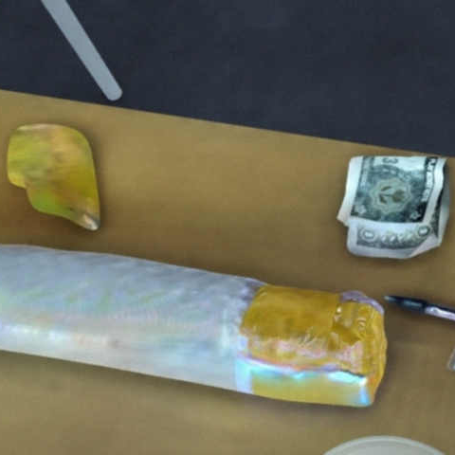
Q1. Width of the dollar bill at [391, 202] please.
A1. 0.076 m

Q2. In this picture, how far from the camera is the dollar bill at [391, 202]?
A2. 0.719 m

